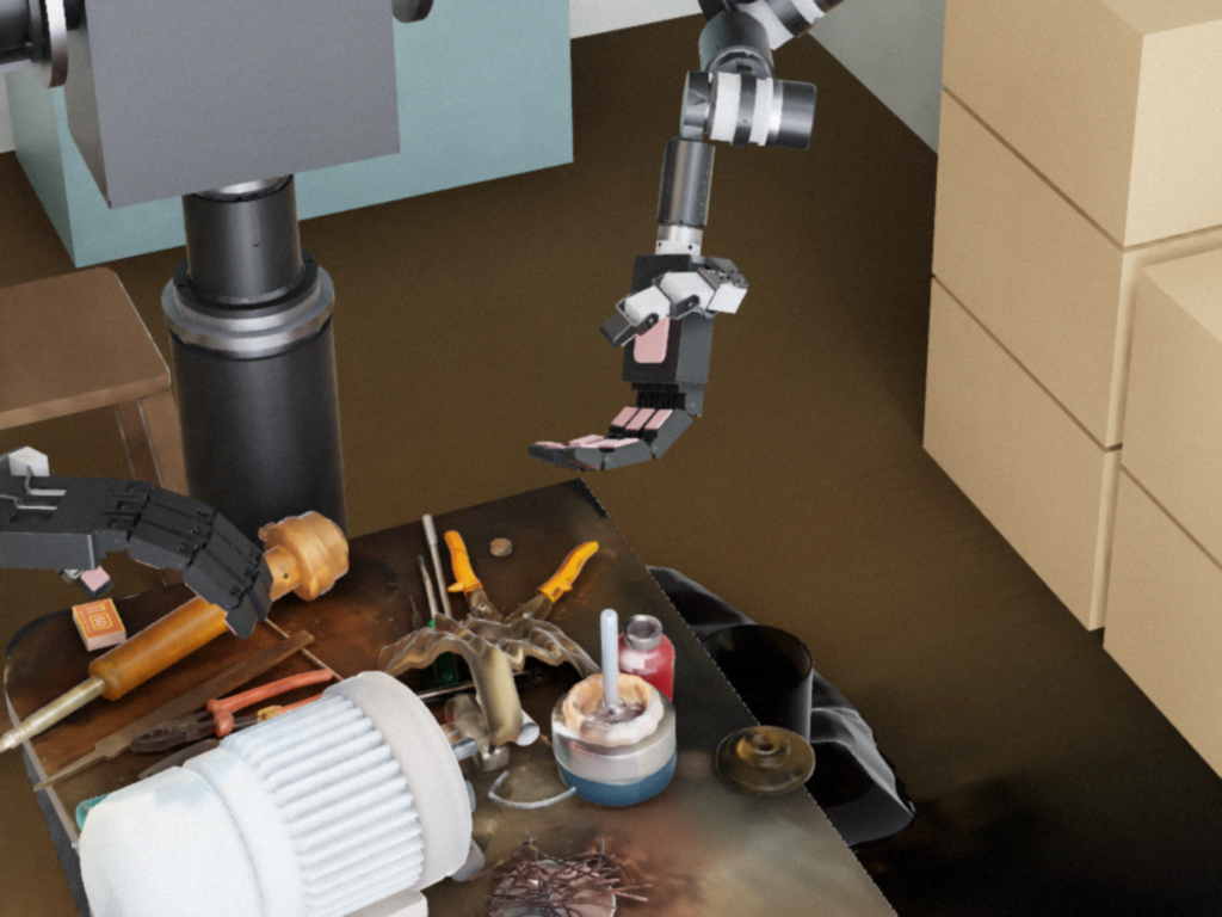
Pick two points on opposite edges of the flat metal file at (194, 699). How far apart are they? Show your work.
Physical size ≈ 32.6 cm
Endpoints: (33, 790), (310, 635)
Size in the image = √((310 - 33)² + (790 - 635)²) = 317 px
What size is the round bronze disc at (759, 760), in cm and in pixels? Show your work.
Physical size ≈ 9.3 cm
Endpoints: (716, 760), (815, 760)
Size in the image = 815 - 716 = 99 px
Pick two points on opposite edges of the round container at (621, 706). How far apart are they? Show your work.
Physical size ≈ 11.2 cm
Endpoints: (552, 710), (672, 704)
Size in the image = √((672 - 552)² + (710 - 704)²) = 120 px
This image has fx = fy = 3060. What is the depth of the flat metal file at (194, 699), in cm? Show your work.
Depth = focal length × physical size / size in the image = 3060 × 32.6 / 317 = 314.7 cm
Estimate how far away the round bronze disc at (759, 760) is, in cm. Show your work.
Depth = focal length × physical size / size in the image = 3060 × 9.3 / 99 = 287.5 cm
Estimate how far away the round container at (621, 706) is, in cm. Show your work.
Depth = focal length × physical size / size in the image = 3060 × 11.2 / 120 = 285.6 cm
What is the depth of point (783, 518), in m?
4.51
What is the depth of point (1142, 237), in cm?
392.7
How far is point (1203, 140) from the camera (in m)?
3.88
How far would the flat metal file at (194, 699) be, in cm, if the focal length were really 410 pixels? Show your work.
Depth = focal length × physical size / size in the image = 410 × 32.6 / 317 = 42.2 cm
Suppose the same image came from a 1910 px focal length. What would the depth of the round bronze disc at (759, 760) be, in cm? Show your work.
Depth = focal length × physical size / size in the image = 1910 × 9.3 / 99 = 179.4 cm
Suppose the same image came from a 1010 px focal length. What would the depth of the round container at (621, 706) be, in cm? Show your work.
Depth = focal length × physical size / size in the image = 1010 × 11.2 / 120 = 94.3 cm
